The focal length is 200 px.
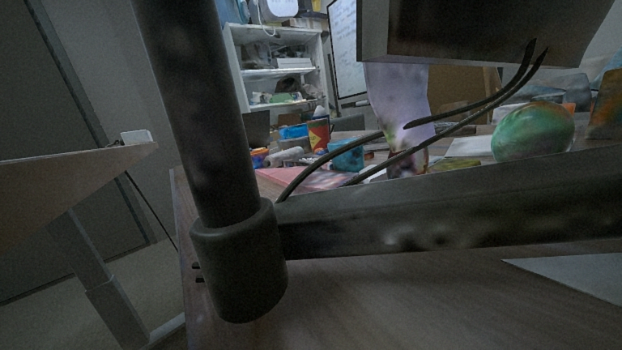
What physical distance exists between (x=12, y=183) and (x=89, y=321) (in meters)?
1.79

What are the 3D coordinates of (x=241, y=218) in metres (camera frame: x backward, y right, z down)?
(-0.104, -0.037, 0.023)

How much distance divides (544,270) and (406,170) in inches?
4.89

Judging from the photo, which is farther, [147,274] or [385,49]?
[147,274]

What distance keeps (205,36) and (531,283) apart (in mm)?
213

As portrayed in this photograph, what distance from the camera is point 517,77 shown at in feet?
0.60

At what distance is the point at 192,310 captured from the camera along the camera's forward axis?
137 mm

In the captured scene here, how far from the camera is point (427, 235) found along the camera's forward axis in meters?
0.10

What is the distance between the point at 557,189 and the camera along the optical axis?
88 mm

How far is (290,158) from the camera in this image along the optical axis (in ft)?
1.66

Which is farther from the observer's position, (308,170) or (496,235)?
(308,170)

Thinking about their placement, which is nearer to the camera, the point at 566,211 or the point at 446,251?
the point at 566,211

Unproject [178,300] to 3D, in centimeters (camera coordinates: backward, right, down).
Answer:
(-114.9, -77.2, 73.4)

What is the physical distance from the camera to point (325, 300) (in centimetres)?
12.6

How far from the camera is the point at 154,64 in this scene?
0.277 feet

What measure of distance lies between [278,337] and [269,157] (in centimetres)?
40.1

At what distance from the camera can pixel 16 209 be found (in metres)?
0.06

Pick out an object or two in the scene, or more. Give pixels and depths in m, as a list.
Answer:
- grey triangle (599, 275): 0.108 m
